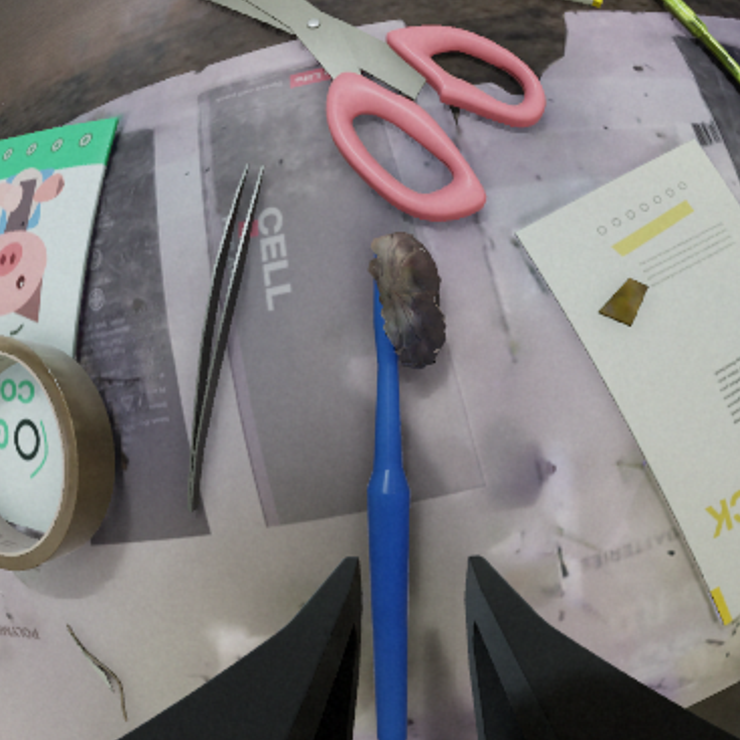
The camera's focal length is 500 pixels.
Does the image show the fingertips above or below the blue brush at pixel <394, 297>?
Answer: below
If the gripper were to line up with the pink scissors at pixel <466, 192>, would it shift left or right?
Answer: right
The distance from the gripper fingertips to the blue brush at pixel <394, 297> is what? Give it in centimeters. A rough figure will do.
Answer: roughly 9 cm
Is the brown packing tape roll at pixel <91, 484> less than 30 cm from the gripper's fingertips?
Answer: yes
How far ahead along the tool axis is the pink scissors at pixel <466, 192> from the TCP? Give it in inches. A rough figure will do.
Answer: roughly 4 in
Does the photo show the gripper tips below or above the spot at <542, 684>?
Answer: above
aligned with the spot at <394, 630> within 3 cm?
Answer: no
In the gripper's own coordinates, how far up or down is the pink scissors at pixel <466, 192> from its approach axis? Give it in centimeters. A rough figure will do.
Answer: 8 cm up
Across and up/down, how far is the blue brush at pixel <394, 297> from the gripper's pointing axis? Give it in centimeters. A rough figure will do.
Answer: 1 cm left and 5 cm up
